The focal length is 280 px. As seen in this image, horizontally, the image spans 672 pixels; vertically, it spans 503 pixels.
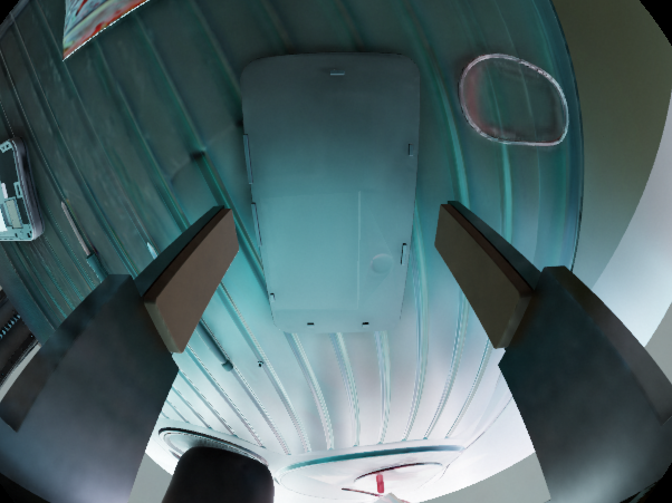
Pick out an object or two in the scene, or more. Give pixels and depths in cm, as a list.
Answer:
- screwdriver [210,344]: 12.3 cm
- rubber band [537,69]: 6.5 cm
- grey back cover [309,154]: 8.5 cm
- silver open phone [22,212]: 7.7 cm

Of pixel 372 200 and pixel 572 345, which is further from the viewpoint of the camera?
pixel 372 200

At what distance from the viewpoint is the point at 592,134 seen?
3.08 inches

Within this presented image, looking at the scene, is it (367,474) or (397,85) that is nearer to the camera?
(397,85)

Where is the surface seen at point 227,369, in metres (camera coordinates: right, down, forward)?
(-0.059, 0.064, 0.132)

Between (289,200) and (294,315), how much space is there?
0.051m

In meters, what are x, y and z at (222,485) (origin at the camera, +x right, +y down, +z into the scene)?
(-0.098, 0.206, 0.166)

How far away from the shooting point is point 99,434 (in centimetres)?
2.4

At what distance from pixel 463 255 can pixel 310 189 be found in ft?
0.173

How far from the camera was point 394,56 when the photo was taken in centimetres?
6.9

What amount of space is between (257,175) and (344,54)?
49 mm

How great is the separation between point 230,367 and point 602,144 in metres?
0.221

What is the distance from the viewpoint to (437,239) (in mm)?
85

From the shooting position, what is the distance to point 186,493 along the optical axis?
0.490 feet

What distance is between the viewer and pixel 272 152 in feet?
0.276

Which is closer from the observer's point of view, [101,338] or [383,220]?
[101,338]

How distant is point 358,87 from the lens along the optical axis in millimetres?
75

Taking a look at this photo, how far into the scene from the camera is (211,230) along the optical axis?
0.220 feet
